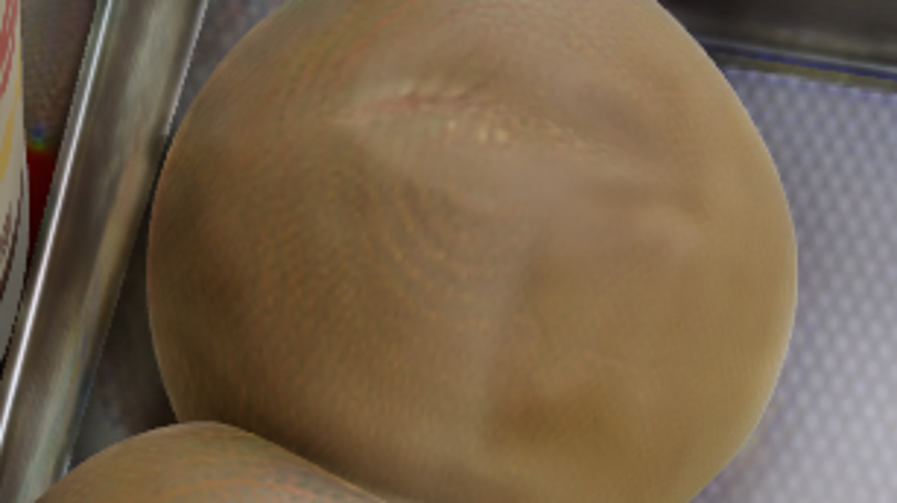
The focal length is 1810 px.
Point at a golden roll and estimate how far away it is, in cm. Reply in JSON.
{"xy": [603, 290], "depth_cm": 26.2}
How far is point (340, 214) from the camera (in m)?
0.26
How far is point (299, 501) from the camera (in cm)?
26.1
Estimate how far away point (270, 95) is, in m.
0.28
